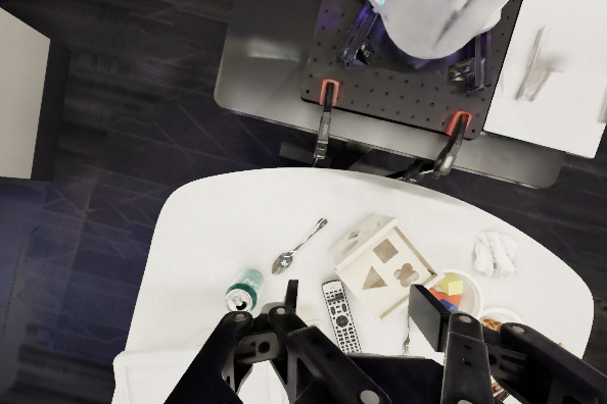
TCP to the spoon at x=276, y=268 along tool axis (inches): 14.7
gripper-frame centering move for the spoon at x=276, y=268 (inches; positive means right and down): -4.1, 5.5
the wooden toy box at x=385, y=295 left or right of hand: right
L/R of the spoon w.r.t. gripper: left
